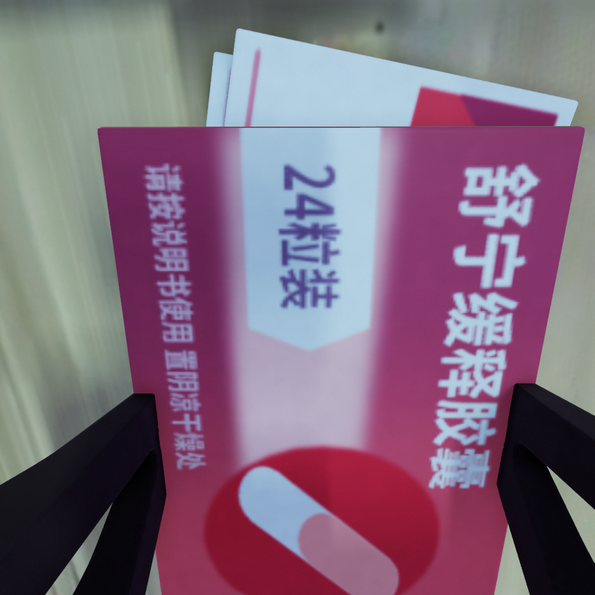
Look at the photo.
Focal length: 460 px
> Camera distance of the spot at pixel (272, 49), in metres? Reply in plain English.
Seen from the camera, the spot at pixel (272, 49) lies at a depth of 0.097 metres.
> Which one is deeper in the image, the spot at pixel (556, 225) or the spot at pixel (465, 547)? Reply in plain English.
Of the two, the spot at pixel (465, 547) and the spot at pixel (556, 225), the farther is the spot at pixel (465, 547).
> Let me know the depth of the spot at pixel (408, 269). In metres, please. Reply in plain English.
Measured from the camera, the spot at pixel (408, 269) is 0.077 metres away.
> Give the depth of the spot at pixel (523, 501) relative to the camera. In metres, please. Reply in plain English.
By my estimate, the spot at pixel (523, 501) is 0.081 metres from the camera.
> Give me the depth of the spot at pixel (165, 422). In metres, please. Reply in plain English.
The z-distance from the camera to the spot at pixel (165, 422) is 0.088 metres.
